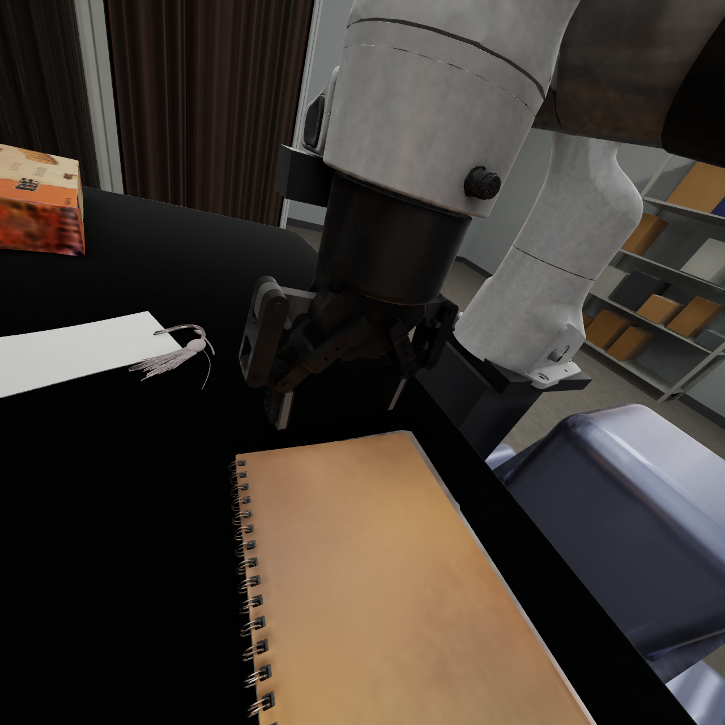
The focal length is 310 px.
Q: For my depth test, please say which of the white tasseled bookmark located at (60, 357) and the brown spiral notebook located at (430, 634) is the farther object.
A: The white tasseled bookmark.
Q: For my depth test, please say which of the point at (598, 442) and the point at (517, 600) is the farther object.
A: The point at (598, 442).
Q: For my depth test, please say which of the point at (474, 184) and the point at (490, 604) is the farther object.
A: The point at (490, 604).
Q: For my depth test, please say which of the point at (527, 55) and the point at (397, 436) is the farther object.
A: The point at (397, 436).
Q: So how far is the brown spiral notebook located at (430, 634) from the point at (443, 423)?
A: 17.9 centimeters.
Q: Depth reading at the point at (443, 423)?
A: 31.1 centimeters.
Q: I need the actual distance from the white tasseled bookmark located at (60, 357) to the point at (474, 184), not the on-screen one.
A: 29.8 centimeters.
